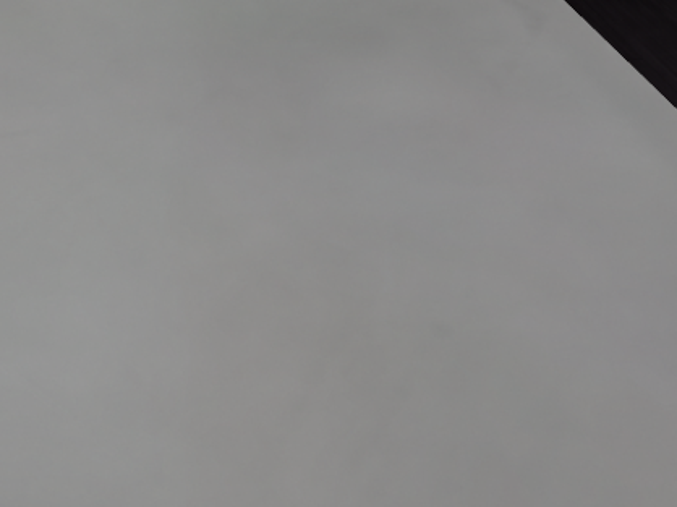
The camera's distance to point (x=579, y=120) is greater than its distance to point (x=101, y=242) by 0.084 m.
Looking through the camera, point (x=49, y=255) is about 0.178 m away.
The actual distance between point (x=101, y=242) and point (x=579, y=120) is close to 0.157 m.
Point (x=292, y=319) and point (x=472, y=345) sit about 0.039 m from each other.
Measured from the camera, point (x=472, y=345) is 0.178 m away.
